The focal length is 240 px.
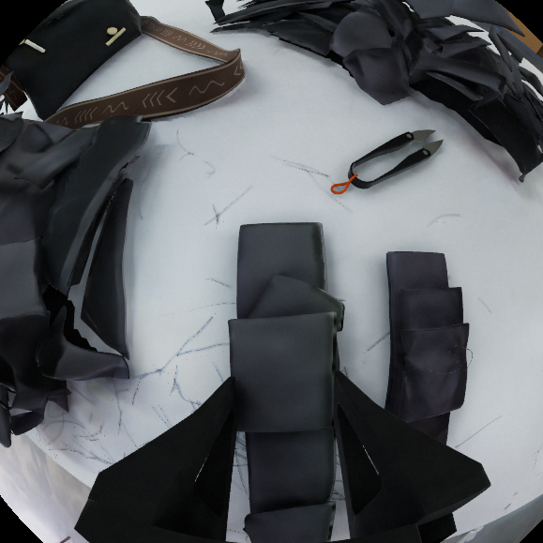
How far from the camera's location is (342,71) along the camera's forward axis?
174mm

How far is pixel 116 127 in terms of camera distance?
0.14 metres

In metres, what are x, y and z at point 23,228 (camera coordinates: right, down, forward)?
(-0.159, -0.030, 0.097)

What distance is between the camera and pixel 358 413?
0.204 ft

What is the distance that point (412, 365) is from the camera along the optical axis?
10.0 centimetres

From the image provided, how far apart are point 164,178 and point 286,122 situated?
9.7cm

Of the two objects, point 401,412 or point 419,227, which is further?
point 419,227

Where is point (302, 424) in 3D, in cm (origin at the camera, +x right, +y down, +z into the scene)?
(1.3, 6.7, 9.2)

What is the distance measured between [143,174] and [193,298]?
0.10 metres

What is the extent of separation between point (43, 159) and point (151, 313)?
14.5 centimetres

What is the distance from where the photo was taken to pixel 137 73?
195 mm

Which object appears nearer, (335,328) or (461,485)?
(461,485)

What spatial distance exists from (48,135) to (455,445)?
15.46 inches

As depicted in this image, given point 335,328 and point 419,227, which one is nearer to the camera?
point 335,328

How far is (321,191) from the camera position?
143mm

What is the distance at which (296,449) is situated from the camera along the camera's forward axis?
0.318 ft

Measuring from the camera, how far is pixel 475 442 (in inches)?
3.90
